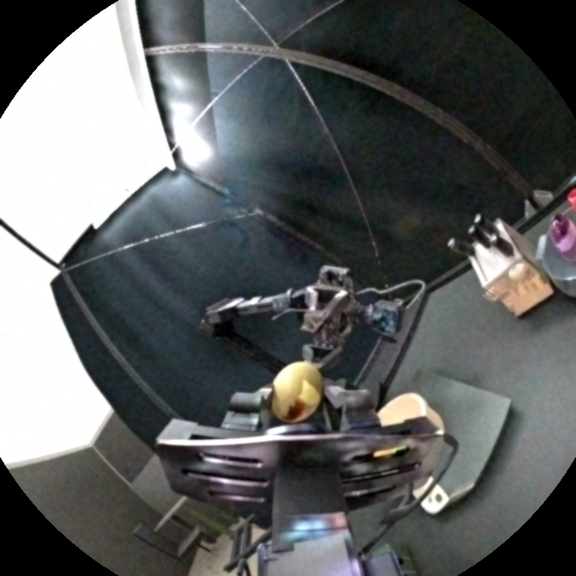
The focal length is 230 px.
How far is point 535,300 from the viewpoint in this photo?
18.6 cm

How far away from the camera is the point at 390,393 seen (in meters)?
0.466

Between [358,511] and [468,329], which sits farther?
[468,329]

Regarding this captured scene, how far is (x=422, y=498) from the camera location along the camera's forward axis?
6.0cm

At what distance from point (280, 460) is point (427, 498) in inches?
9.86

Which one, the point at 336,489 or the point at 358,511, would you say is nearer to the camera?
the point at 336,489

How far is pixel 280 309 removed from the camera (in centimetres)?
47.8

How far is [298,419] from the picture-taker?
0.163 metres

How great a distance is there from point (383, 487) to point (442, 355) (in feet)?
0.893

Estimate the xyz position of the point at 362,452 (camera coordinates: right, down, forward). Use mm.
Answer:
(33, 74, 81)

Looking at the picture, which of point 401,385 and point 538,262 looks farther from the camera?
point 401,385

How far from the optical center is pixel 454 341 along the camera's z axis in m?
0.362

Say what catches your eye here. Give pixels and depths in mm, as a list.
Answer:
- yellow fruit (292, 385): 168 mm
- black handled knife (466, 247): 232 mm

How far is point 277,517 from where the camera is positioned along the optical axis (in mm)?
53

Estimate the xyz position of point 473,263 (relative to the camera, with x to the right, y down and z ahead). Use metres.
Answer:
(0.251, -0.033, 0.240)

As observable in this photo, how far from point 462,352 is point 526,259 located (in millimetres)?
216

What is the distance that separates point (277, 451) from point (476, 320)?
43.2 centimetres

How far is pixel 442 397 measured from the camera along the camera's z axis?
26.1 centimetres
